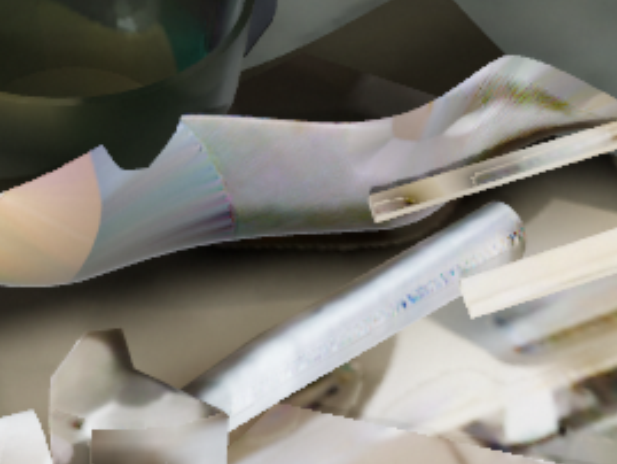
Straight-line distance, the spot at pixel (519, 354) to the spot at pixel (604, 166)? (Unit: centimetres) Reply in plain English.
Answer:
The distance separating the spot at pixel (519, 354) and the spot at pixel (604, 166) is roughly 14.7 centimeters.
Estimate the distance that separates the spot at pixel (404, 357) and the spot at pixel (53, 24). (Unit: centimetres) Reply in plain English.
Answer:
distance from the spot at pixel (404, 357) to the spot at pixel (53, 24) is roughly 23.6 centimeters
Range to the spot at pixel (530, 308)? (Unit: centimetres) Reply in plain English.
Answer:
From the viewpoint of this photo, the spot at pixel (530, 308) is 62.3 centimeters away.
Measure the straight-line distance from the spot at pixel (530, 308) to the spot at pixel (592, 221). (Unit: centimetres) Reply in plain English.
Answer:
Measured in 3D, the distance from the spot at pixel (530, 308) to the spot at pixel (592, 221) is 7.4 centimeters.
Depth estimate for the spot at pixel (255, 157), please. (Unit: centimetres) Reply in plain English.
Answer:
Along the camera's viewing axis, the spot at pixel (255, 157) is 55.7 centimeters out.
